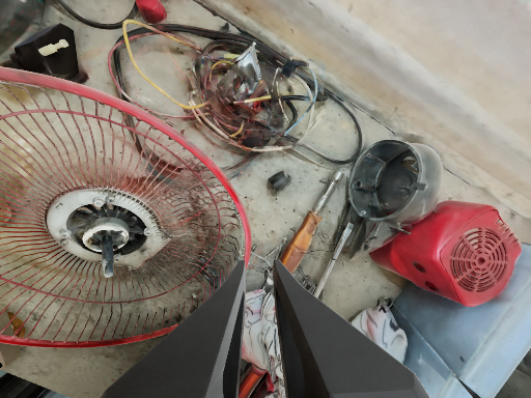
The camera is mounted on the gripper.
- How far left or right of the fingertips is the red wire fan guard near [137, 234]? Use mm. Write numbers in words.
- One hundred thirty-seven millimetres to the left.
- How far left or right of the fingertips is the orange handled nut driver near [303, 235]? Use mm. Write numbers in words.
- Fifty-nine millimetres to the right.
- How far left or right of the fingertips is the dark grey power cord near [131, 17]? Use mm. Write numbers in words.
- One hundred forty-seven millimetres to the left.
